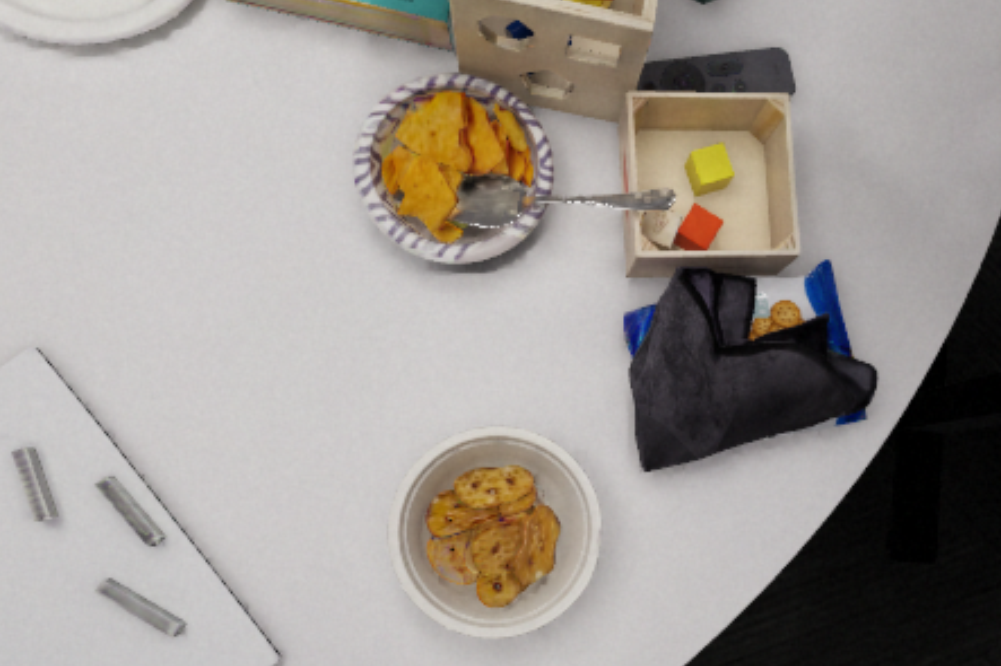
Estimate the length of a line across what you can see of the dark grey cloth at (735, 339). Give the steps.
True size: about 14.0 cm
Opposite edges: (715, 270), (764, 437)
Apparent size = sqrt((764 - 715)^2 + (437 - 270)^2) = 174 px
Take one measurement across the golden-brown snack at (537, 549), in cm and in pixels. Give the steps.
True size: about 6.0 cm
Opposite edges: (528, 584), (549, 508)
Apparent size = sqrt((549 - 528)^2 + (584 - 508)^2) = 79 px
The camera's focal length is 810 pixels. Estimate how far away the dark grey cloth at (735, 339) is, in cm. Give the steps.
Depth = focal length * true size / apparent size = 810 * 14.0 / 174 = 65.2 cm
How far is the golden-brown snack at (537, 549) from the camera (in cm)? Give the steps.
Depth = focal length * true size / apparent size = 810 * 6.0 / 79 = 61.5 cm
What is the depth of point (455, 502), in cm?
61.8
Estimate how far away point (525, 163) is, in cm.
64.5
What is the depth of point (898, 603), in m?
1.493
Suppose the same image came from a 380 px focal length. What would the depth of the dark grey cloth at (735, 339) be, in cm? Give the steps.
Depth = focal length * true size / apparent size = 380 * 14.0 / 174 = 30.6 cm
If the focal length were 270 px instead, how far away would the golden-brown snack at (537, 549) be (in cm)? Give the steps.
Depth = focal length * true size / apparent size = 270 * 6.0 / 79 = 20.5 cm
